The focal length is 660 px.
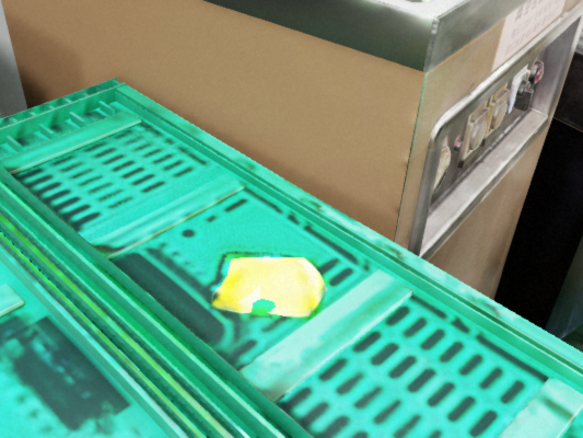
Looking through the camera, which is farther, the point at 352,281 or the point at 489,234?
the point at 489,234

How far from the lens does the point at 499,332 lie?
0.442 m

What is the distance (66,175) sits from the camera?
0.587m

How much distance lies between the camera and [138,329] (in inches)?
17.48

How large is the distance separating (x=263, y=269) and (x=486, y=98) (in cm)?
27.9

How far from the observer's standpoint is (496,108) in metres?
0.741

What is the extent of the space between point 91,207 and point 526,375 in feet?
1.174

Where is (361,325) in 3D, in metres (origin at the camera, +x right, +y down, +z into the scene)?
(0.047, 0.072, 0.446)

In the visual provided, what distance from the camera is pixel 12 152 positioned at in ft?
2.016

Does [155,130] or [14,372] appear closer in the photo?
[14,372]

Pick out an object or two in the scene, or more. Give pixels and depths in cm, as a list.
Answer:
- yellow scrap (246, 280): 48.0 cm

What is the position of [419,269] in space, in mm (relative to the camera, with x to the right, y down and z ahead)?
(92, 37, 479)

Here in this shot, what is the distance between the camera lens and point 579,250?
1073 mm

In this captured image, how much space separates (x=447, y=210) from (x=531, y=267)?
517mm

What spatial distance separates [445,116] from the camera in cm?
54.9

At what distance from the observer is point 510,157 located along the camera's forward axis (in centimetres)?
80.1

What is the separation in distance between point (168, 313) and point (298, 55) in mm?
239

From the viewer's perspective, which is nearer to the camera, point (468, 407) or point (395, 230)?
point (468, 407)
